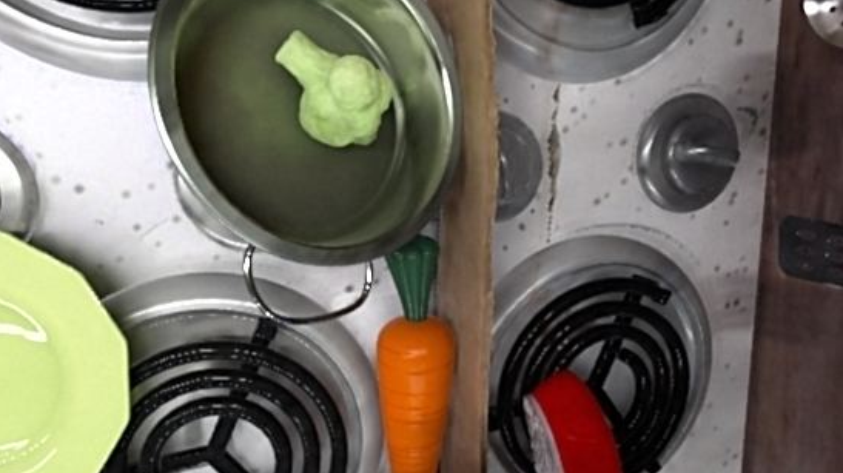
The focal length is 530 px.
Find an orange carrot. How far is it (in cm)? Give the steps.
Pixel: (424, 370)
Endpoints: (377, 369), (452, 369)
Span in the image = 452 − 377 = 75 px
Actual span ≈ 2.7 cm
Distance from the camera = focal length × actual span ÷ span in the image = 530 × 2.7 ÷ 75 = 19.1 cm
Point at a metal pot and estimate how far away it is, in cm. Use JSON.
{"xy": [228, 54], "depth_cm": 15.8}
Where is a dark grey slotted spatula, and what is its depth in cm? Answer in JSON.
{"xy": [789, 256], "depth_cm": 21.6}
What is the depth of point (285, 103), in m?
0.168
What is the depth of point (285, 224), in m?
0.170
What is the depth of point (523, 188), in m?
0.205
